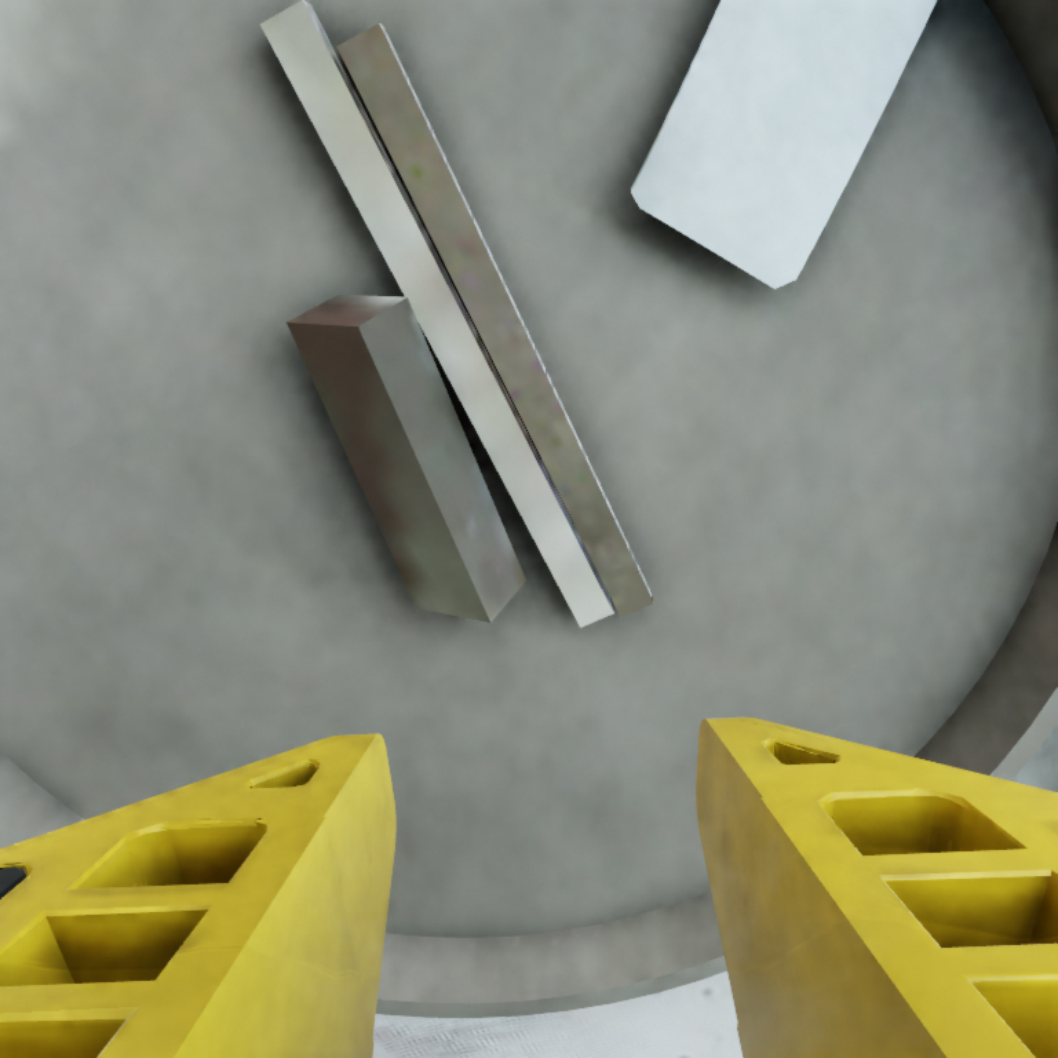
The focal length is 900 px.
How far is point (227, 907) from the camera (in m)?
0.058
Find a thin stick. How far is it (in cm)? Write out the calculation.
Position in the image: (594, 509)
Edge pixels: (359, 34), (639, 608)
Size in the image = √((639 − 359)² + (608 − 34)²) = 639 px
Real size ≈ 10.5 cm
Depth = focal length × real size ÷ size in the image = 900 × 10.5 ÷ 639 = 14.8 cm
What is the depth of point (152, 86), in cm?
13.6
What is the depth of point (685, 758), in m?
0.195
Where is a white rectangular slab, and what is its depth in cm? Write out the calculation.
Position in the image: (795, 91)
Edge pixels: (691, 62), (863, 148)
Size in the image = √((863 − 691)² + (148 − 62)²) = 192 px
Real size ≈ 3.0 cm
Depth = focal length × real size ÷ size in the image = 900 × 3.0 ÷ 192 = 14.1 cm
